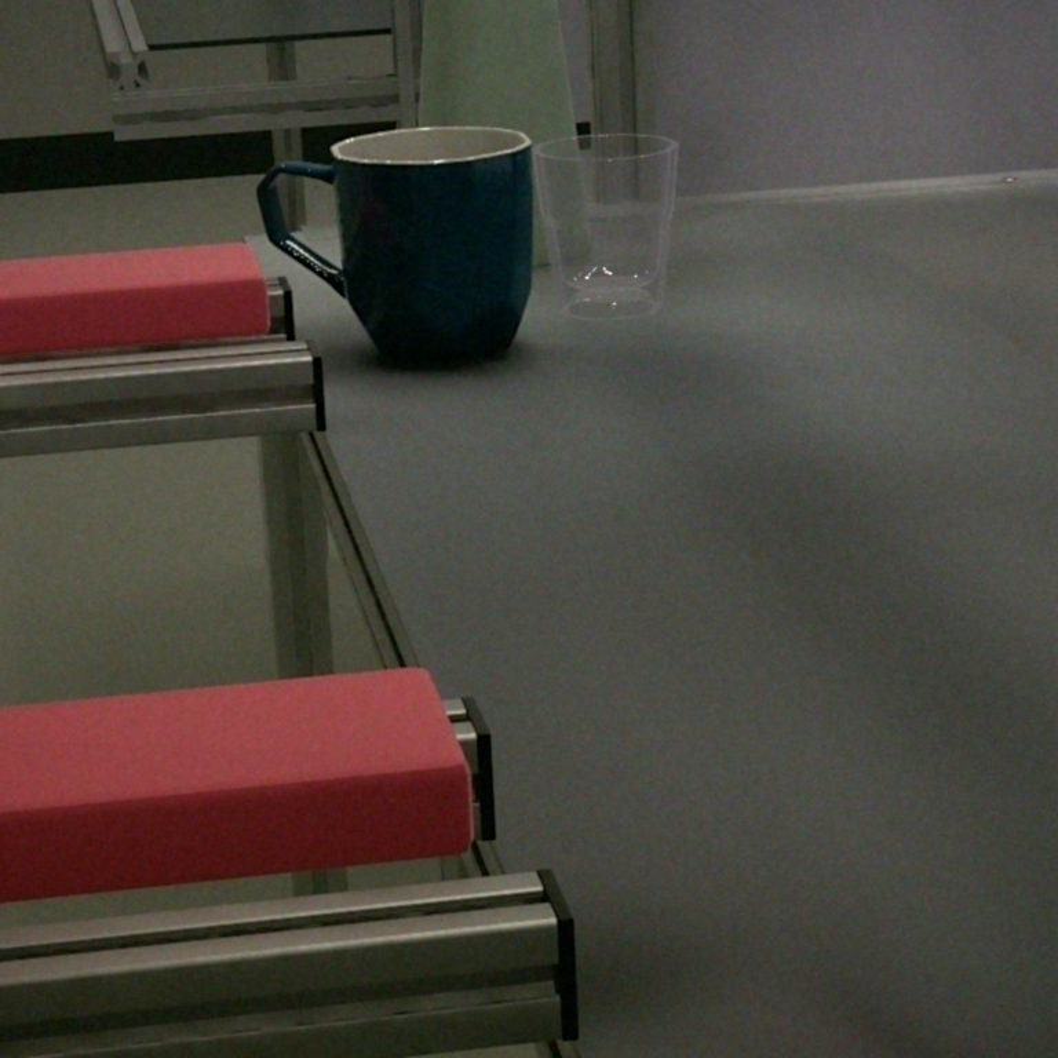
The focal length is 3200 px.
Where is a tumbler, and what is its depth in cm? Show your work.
Pixel: (624, 207)
Edge pixels: (542, 226), (670, 226)
Span in the image = 670 - 542 = 128 px
True span ≈ 5.6 cm
Depth = focal length · true span / span in the image = 3200 · 5.6 / 128 = 140.0 cm
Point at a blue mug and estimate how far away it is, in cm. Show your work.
Pixel: (438, 251)
Edge pixels: (274, 245), (533, 245)
Span in the image = 533 - 274 = 259 px
True span ≈ 11.4 cm
Depth = focal length · true span / span in the image = 3200 · 11.4 / 259 = 140.8 cm
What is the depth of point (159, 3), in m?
2.510
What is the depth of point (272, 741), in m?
0.759
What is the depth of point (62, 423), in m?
1.228
